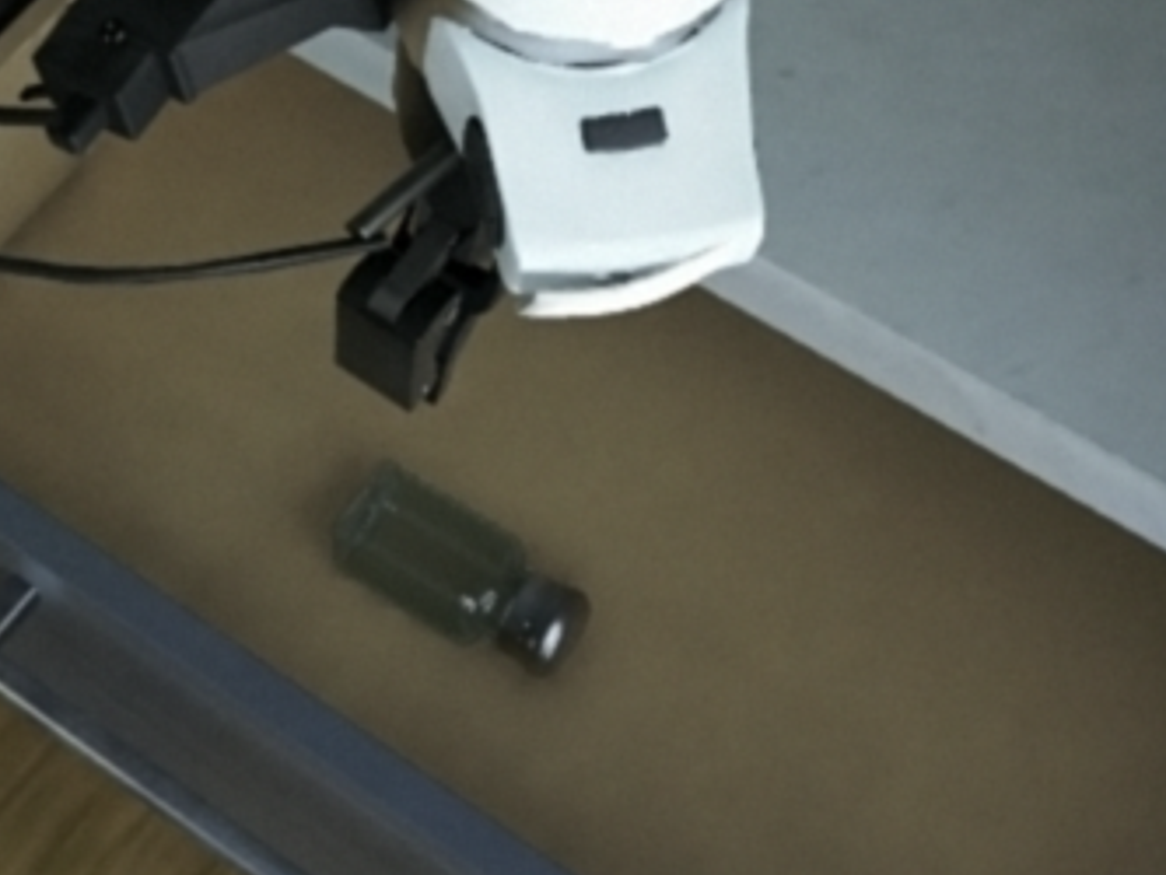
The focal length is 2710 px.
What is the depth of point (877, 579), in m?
1.04
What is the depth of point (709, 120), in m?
0.65
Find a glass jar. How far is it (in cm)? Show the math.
Pixel: (474, 582)
Opposite edges: (348, 504), (511, 605)
Size in pixels = sqrt((511 - 348)**2 + (605 - 504)**2) = 192 px
Actual size ~ 7.2 cm
Depth = focal length * actual size / size in pixels = 2710 * 7.2 / 192 = 101.6 cm
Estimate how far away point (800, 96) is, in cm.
94.9
